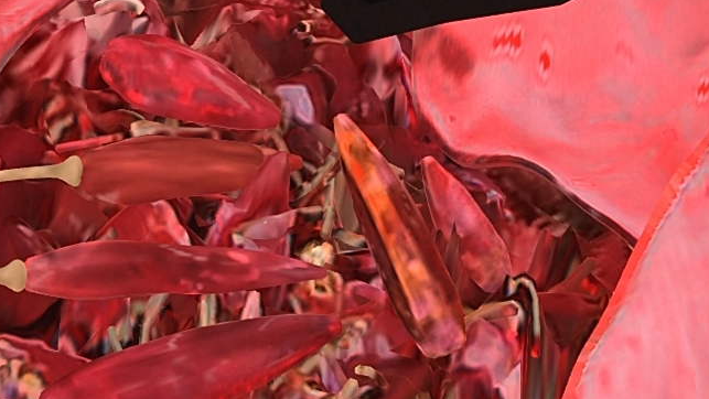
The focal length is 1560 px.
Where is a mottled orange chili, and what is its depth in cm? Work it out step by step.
Location: (390, 217)
Edge pixels: (341, 113), (449, 353)
Size in the image = sqrt((449 - 341)**2 + (353 - 113)**2) = 263 px
Actual size ~ 9.1 cm
Depth = focal length * actual size / size in the image = 1560 * 9.1 / 263 = 54.0 cm
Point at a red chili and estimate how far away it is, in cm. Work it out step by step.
Location: (196, 172)
Edge pixels: (175, 136), (183, 197)
Size in the image = sqrt((183 - 175)**2 + (197 - 136)**2) = 62 px
Actual size ~ 2.1 cm
Depth = focal length * actual size / size in the image = 1560 * 2.1 / 62 = 52.8 cm
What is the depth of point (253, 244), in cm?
53.9
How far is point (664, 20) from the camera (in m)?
0.55
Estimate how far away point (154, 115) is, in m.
0.57
